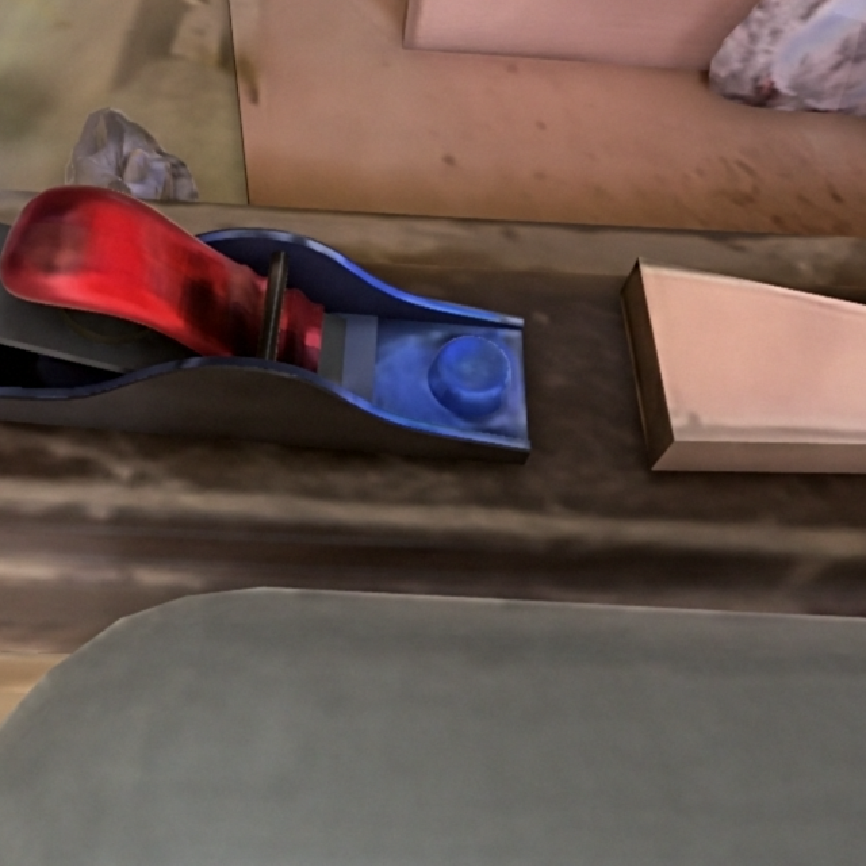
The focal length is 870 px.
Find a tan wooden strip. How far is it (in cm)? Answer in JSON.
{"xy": [826, 391], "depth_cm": 23.3}
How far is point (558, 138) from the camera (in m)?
0.404
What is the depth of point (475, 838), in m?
0.090
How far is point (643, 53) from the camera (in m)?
0.431
